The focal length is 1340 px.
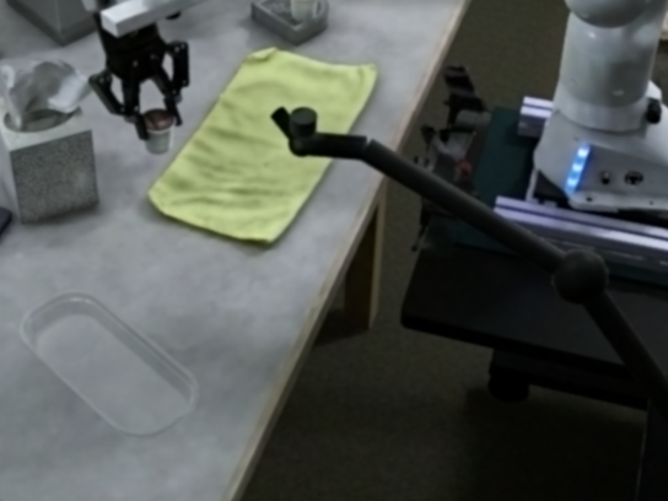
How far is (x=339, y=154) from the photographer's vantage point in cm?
137.4

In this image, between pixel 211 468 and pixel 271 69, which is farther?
pixel 271 69

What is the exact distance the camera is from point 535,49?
3.358m

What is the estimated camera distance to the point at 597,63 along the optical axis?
5.423 feet

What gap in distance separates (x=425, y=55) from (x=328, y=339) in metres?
0.771

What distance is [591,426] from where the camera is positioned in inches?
99.27

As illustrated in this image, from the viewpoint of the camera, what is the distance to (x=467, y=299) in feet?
5.635

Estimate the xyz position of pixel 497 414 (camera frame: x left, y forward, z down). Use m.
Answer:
(-0.302, 2.533, 0.303)

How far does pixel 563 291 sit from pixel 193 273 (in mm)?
535

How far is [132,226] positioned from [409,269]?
3.651ft

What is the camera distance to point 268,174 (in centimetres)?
183.4

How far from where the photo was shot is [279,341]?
1632 mm

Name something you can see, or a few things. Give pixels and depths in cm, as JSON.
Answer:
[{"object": "white wipe", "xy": [70, 82], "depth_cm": 172.5}, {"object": "drip tray", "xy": [275, 4], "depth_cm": 209.4}, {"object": "clear tray", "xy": [134, 386], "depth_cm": 157.1}, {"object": "coffee pod", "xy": [155, 117], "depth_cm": 172.9}]

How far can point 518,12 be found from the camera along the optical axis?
3470 mm

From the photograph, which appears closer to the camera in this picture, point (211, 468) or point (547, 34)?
point (211, 468)

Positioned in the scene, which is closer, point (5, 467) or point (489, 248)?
point (5, 467)

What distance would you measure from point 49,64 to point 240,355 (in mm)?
454

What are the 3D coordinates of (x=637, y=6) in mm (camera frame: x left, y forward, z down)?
(-335, 1512, -270)
